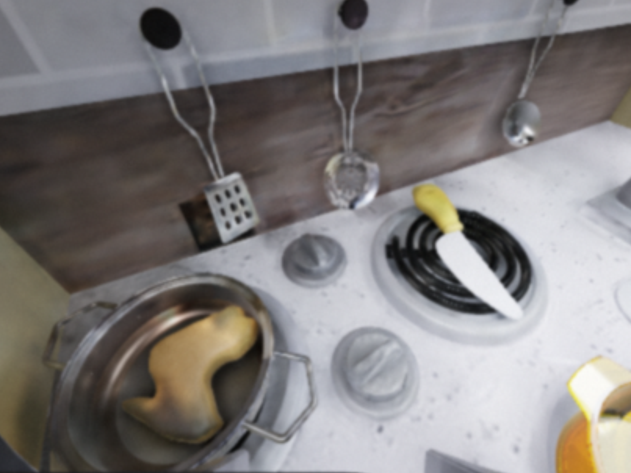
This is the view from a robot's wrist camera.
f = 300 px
Comparing how far the toy food at (210, 345) and the silver round skimmer at (356, 202) are from the camera, the farther is the silver round skimmer.
From the lens, the silver slotted spatula at (212, 190) is about 20.9 cm away.
Measured from the camera, the surface at (398, 329) is 20.8 cm away.
The 3D distance between the silver round skimmer at (356, 202) and the silver slotted spatula at (212, 190) comes to 11.9 cm.
The straight-line distance between the toy food at (210, 345) and the surface at (530, 425) is 17.8 cm.
From the viewpoint of this photo, the stove knob at (371, 375) is 17.6 cm away.
The white utensil at (462, 268) sits 21.2 cm from the camera.
